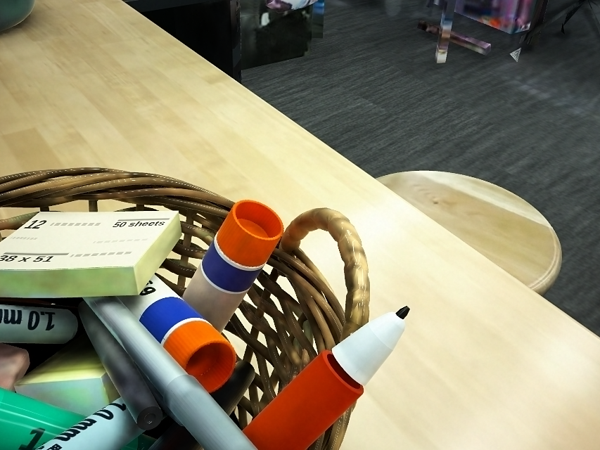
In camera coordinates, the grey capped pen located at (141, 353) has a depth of 15.9 cm.
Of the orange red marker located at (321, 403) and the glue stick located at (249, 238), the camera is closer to the orange red marker.
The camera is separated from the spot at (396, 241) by 39.3 cm.
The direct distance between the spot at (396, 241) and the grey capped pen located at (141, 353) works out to 25.5 cm.
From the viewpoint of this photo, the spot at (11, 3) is 64.2 cm away.
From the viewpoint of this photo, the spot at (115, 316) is 17.4 cm away.
